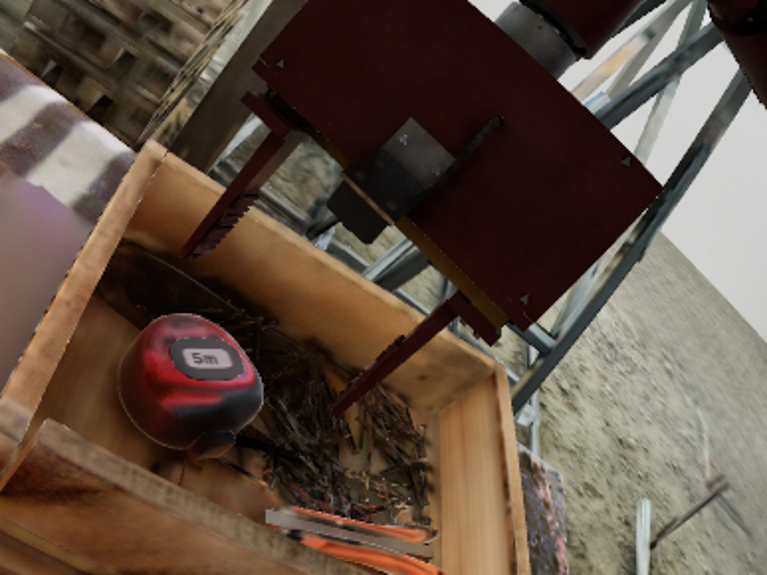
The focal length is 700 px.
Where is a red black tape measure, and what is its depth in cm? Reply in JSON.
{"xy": [191, 383], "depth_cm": 35.9}
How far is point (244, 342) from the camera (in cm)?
46.5
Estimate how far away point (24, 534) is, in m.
0.298
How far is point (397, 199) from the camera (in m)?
0.261
